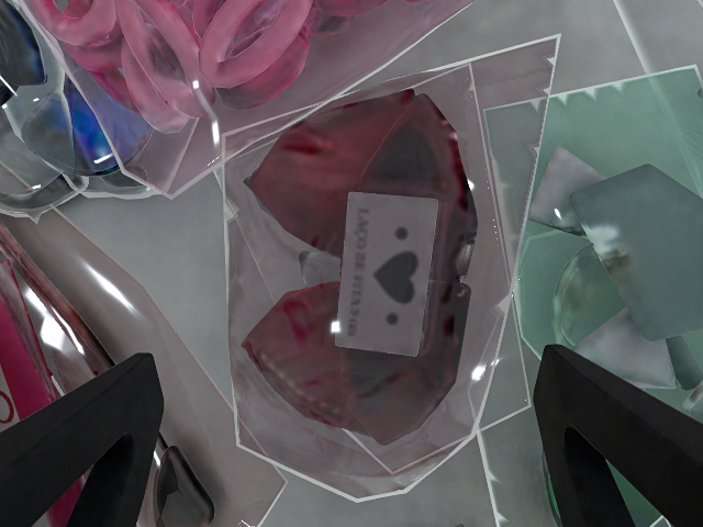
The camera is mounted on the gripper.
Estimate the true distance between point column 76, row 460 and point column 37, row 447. I get 1.0 cm.
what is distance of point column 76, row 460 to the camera 7.3 cm.
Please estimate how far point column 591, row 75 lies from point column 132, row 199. My estimate is 15.7 cm.
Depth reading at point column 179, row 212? Looks like 17.6 cm.
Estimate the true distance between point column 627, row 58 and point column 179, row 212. It comes to 15.6 cm.
